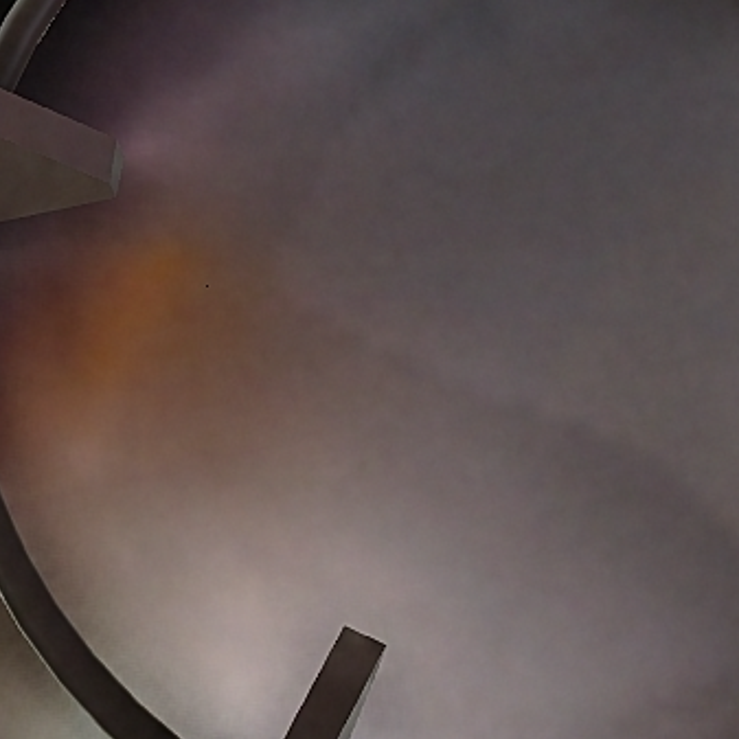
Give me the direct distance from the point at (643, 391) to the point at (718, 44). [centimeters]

It's about 4.8 centimeters.

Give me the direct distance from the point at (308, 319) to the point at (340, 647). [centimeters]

It's about 5.5 centimeters.

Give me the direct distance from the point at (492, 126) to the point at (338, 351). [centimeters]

It's about 3.6 centimeters.

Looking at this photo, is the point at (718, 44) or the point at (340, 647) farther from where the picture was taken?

It's the point at (718, 44).

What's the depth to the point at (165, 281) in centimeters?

It's about 24.3 centimeters away.

